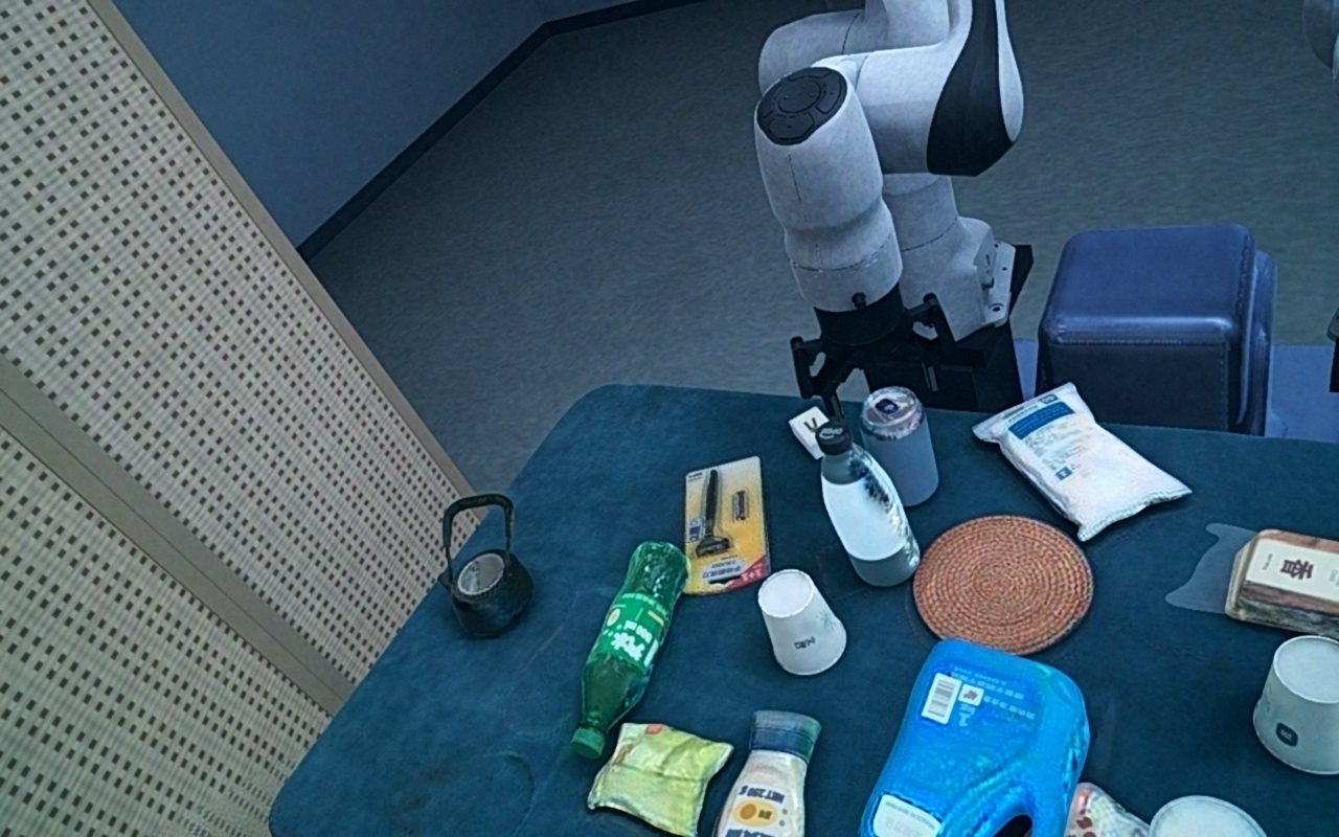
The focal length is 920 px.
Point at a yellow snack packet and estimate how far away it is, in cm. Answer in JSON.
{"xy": [668, 778], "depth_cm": 82.2}
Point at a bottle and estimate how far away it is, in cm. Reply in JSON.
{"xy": [887, 535], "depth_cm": 85.6}
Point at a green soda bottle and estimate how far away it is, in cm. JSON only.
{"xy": [615, 655], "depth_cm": 89.0}
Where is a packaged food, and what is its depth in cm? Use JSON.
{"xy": [1255, 580], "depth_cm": 74.1}
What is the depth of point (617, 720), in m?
0.884
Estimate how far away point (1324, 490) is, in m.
0.814
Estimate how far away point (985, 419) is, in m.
1.022
